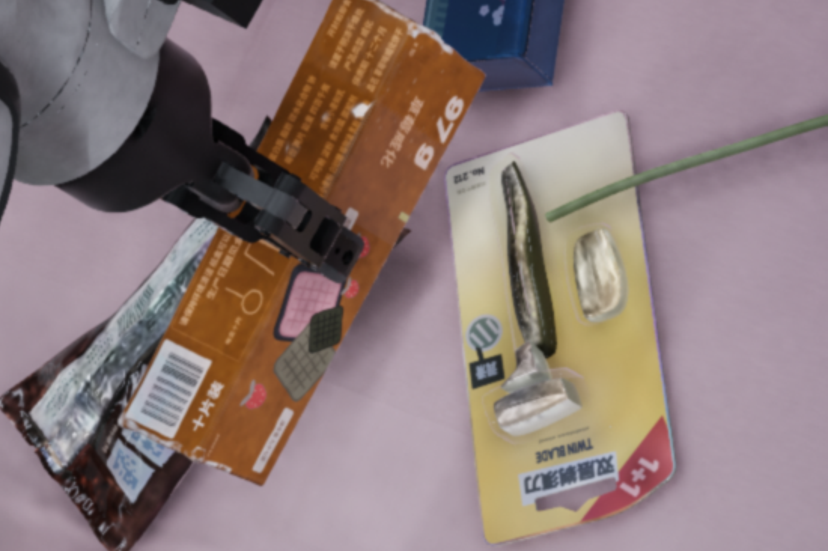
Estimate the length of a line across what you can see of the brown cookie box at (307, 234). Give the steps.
Physical span ≈ 20.8 cm
Opposite edges: (193, 461), (416, 22)
Span in the image = √((416 − 193)² + (461 − 22)²) = 492 px
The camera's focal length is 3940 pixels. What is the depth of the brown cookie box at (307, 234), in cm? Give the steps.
Distance = focal length × physical span ÷ span in the image = 3940 × 20.8 ÷ 492 = 166.6 cm
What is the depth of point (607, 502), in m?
1.702
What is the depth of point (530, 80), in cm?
179.9
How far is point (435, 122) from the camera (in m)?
1.689
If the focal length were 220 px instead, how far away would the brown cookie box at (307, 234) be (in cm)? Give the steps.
Distance = focal length × physical span ÷ span in the image = 220 × 20.8 ÷ 492 = 9.3 cm
